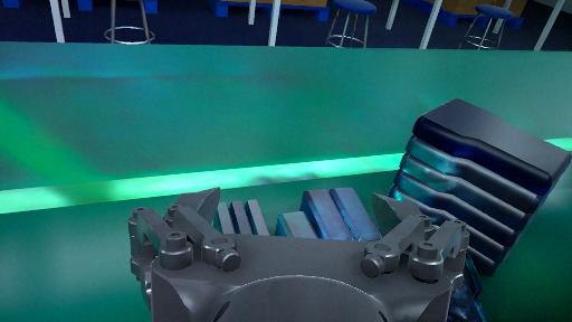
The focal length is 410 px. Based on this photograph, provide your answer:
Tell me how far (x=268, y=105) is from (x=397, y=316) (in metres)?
0.64

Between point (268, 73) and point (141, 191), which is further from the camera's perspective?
point (268, 73)

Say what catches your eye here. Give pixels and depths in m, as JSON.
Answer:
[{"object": "shell", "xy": [493, 183], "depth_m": 0.417}]

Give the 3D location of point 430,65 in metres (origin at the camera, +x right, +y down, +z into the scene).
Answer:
(0.368, -0.243, 1.034)

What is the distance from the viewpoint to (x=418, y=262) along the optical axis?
121 millimetres

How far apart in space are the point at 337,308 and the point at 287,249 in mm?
53

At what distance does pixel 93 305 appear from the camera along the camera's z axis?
14.28 inches

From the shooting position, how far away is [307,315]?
0.271 ft

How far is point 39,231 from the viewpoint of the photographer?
422mm

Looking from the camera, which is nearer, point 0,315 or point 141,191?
point 0,315

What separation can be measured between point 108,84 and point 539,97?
36.80 inches

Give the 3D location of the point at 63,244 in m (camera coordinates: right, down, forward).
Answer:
(-0.226, 0.084, 0.413)

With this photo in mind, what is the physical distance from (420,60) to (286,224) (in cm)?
79.5

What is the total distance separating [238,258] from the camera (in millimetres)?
123

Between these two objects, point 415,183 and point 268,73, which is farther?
point 268,73

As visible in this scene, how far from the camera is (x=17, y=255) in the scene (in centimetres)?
39.4

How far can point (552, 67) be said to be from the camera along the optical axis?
117.3 cm

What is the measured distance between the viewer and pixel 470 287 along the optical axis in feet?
1.39
